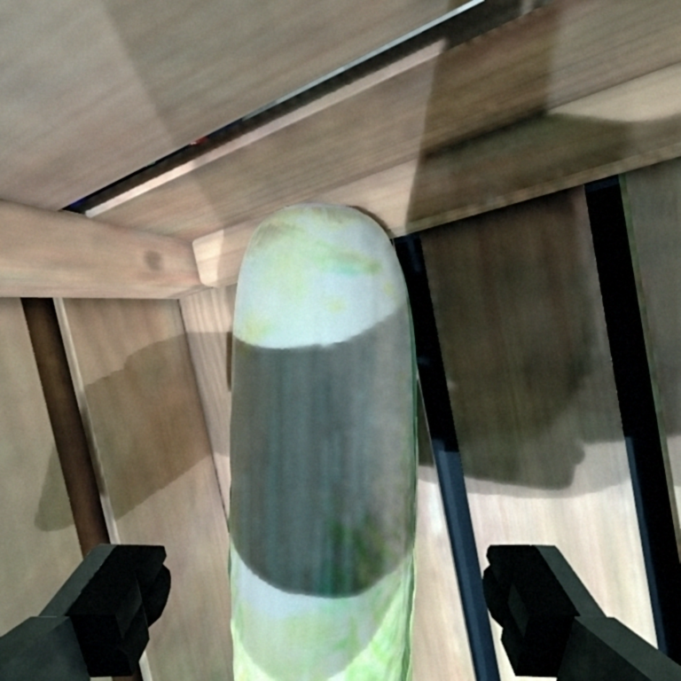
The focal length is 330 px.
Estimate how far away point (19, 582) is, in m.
0.114
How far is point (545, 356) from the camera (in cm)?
13.6
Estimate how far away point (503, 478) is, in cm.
14.6
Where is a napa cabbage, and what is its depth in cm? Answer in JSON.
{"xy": [339, 519], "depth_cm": 10.2}
